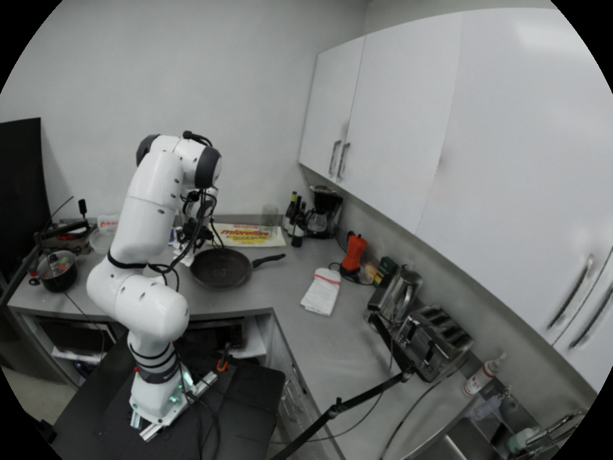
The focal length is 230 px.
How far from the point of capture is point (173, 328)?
1.053 feet

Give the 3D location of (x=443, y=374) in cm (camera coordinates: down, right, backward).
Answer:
(59.8, 57.0, -70.9)

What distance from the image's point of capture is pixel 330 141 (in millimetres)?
1153

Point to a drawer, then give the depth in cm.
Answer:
(279, 363), 104.5 cm

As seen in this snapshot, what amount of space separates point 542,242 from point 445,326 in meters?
0.566

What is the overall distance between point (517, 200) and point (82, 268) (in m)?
1.794

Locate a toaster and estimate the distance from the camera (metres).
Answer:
(427, 335), 0.711 metres

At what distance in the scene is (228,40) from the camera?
99.5cm

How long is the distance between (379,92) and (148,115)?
126.2 centimetres

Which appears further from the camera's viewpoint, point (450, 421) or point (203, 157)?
point (450, 421)

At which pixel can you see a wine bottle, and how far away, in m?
[297, 228], 1.429 m

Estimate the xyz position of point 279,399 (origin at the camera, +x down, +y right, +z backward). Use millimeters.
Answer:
(513, -82, -564)

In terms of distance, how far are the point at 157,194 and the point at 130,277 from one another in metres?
0.164

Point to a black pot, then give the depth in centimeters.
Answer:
(64, 280), 63.7 centimeters

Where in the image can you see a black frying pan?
[218,271]

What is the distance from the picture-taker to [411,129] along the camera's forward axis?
26.17 inches

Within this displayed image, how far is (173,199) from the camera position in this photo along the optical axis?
14.78 inches

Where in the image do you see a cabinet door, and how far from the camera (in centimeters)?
(337, 89), 105.1 centimeters

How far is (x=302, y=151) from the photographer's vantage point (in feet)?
4.890

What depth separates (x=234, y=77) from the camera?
113.2 centimetres

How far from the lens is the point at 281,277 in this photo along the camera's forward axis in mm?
1187

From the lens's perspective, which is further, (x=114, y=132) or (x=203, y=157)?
(x=114, y=132)

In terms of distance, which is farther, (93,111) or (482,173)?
(93,111)
